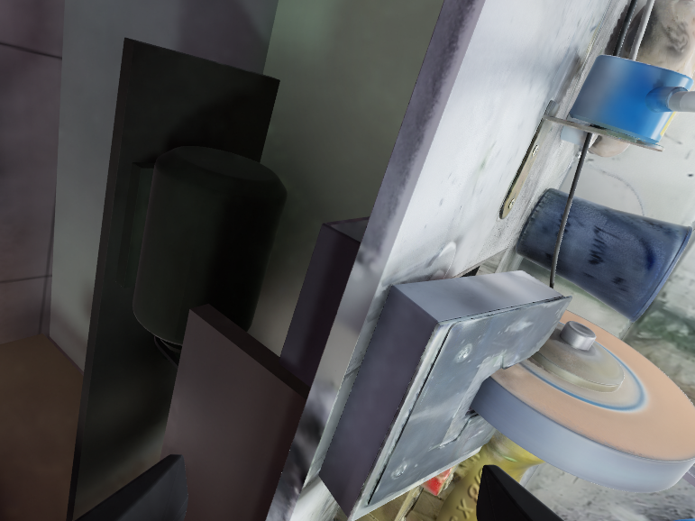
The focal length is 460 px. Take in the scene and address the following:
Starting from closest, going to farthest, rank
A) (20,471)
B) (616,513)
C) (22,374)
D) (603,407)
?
1. (603,407)
2. (616,513)
3. (20,471)
4. (22,374)

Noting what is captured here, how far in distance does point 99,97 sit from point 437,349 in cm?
89.4

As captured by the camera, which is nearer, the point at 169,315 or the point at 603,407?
the point at 603,407

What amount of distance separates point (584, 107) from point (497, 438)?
0.19 metres

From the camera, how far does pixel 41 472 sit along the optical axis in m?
0.80

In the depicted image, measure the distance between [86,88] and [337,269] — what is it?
85.6 cm

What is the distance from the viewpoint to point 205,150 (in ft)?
1.61

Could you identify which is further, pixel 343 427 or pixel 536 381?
pixel 536 381

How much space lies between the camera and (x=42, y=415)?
910 millimetres

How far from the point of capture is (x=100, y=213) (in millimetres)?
909

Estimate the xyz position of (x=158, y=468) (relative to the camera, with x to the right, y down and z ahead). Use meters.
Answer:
(-0.038, 0.042, 0.090)

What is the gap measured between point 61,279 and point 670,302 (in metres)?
1.14

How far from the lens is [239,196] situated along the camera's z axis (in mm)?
425

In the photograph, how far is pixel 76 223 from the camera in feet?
3.18

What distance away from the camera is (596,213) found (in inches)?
13.74

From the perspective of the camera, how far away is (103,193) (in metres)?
0.89

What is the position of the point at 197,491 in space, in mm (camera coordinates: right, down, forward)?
(-105, 162, 316)

